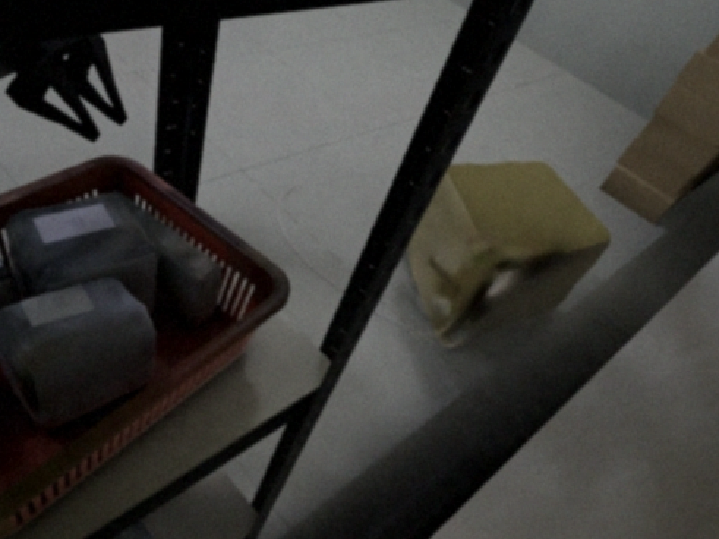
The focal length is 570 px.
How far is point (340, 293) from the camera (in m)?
1.50
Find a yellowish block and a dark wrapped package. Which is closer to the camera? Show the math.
Yellowish block: pixel (479, 273), depth ~ 127.9 cm
Dark wrapped package: pixel (81, 232), depth ~ 49.9 cm
Compare the depths: 49.9 < 127.9
Answer: dark wrapped package
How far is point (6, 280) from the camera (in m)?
0.49
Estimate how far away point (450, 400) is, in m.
1.35
